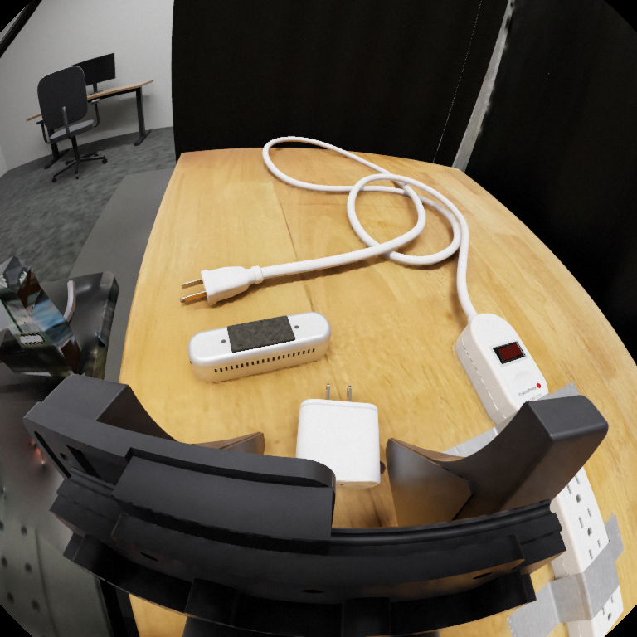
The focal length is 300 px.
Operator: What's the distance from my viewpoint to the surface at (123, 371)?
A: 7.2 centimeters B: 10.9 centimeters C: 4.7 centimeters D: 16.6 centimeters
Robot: D
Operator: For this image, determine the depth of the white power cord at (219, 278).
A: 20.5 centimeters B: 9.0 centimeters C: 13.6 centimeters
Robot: A
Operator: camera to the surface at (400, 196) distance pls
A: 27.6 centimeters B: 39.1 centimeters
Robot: B
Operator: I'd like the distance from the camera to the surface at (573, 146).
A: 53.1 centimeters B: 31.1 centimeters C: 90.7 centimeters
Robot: B
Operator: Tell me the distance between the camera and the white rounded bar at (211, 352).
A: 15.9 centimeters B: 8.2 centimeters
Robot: A
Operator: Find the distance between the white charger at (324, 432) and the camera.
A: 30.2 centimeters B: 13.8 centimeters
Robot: B
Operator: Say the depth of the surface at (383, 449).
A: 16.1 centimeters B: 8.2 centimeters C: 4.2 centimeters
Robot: A
